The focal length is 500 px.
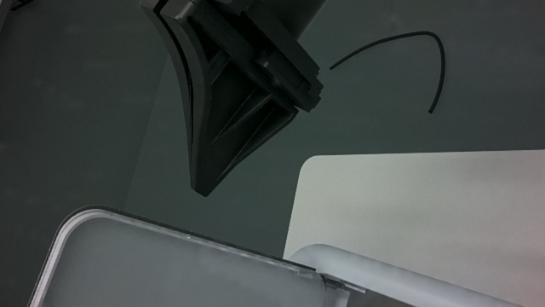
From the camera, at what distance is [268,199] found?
190.8 centimetres

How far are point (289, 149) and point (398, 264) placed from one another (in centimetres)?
126.5

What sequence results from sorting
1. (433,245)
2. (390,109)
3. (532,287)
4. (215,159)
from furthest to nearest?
1. (390,109)
2. (433,245)
3. (532,287)
4. (215,159)

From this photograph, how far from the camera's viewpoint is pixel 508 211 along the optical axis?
1.981 feet

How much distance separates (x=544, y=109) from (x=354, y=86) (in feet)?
2.13

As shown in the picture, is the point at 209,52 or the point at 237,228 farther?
the point at 237,228

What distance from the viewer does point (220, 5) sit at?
0.786 ft

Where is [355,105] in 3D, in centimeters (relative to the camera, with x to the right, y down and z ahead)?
(29.7, -17.2, 178.7)

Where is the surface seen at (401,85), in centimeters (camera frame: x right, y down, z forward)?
(43.5, -22.8, 168.6)

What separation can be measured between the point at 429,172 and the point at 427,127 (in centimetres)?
92.8

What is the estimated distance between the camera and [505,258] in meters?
0.59

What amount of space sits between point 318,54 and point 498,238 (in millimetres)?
1485

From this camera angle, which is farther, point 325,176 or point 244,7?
point 325,176

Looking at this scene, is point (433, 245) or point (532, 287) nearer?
point (532, 287)

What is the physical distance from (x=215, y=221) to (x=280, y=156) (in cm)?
39.8

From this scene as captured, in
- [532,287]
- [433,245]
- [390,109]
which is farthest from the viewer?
[390,109]

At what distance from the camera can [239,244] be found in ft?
6.33

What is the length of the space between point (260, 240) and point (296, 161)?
0.33 meters

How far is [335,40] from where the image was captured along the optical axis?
1961 millimetres

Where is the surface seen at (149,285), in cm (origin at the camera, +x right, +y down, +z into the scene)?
(-6.7, 7.1, 27.0)

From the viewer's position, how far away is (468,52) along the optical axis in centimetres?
156.3

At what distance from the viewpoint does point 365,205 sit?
0.74 m

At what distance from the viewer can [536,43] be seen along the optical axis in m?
1.43
